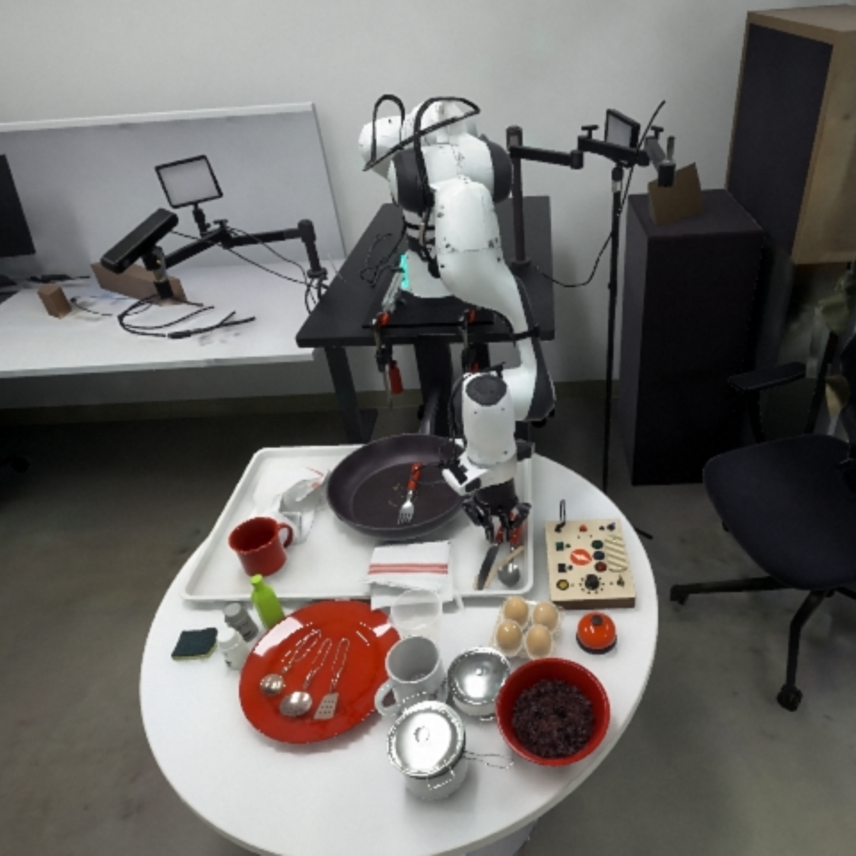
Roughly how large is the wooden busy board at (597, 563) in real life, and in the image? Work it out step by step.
Real size ≈ 14.7 cm
Edge pixels: (547, 566), (629, 562)
Apparent size = √((629 − 547)² + (566 − 562)²) = 82 px
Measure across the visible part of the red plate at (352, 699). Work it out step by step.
Real size ≈ 25.4 cm
Edge pixels: (292, 743), (340, 599)
Apparent size = √((340 − 292)² + (743 − 599)²) = 152 px
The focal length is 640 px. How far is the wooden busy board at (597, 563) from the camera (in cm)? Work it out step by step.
Distance from the camera = focal length × real size ÷ apparent size = 640 × 14.7 ÷ 82 = 114.7 cm
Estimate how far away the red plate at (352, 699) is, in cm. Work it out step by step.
Distance from the camera = focal length × real size ÷ apparent size = 640 × 25.4 ÷ 152 = 106.9 cm
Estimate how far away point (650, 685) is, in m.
1.790
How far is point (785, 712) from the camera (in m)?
1.703
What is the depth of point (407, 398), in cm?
298.5
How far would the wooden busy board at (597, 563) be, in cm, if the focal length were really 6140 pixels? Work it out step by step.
Distance from the camera = focal length × real size ÷ apparent size = 6140 × 14.7 ÷ 82 = 1100.7 cm
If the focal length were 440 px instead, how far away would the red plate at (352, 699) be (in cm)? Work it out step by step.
Distance from the camera = focal length × real size ÷ apparent size = 440 × 25.4 ÷ 152 = 73.5 cm
